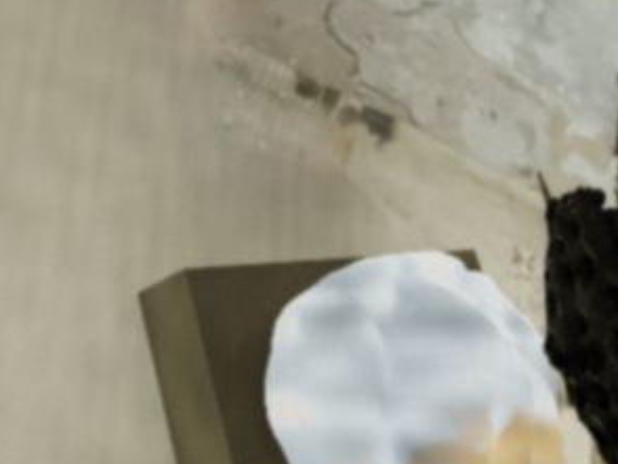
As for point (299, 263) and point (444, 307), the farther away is point (299, 263).
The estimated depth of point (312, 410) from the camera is 336mm.
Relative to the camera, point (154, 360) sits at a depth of 427mm.
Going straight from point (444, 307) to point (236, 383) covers 104mm.
